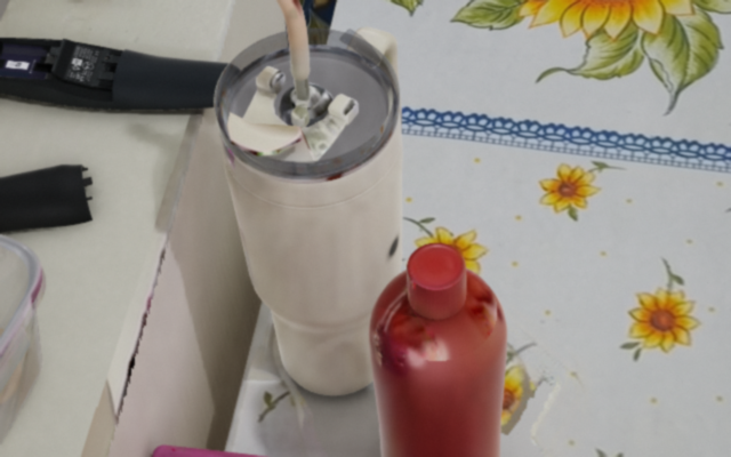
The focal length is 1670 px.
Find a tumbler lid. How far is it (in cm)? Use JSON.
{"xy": [358, 73], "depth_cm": 97.1}
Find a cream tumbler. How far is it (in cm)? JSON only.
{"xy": [335, 264], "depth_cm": 98.3}
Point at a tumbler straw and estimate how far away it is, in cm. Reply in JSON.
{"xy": [302, 72], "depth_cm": 91.5}
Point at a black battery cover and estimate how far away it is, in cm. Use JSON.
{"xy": [40, 209], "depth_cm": 102.1}
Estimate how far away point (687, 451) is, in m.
1.088
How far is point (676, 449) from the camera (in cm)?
109.0
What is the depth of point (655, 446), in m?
1.092
